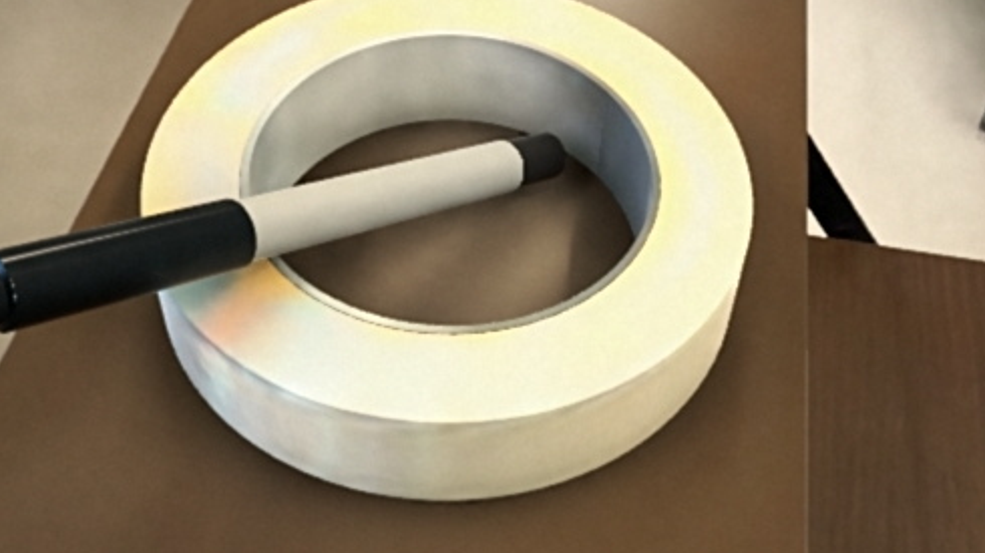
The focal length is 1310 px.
Q1. Set the gripper width for the marker @ (409, 200): how wide is it? Tell me briefly.
A1. Best guess: 1.1 centimetres.

Q2. Report the depth value at the marker @ (409, 200). Tell me briefly.
A2. Around 23.9 centimetres.

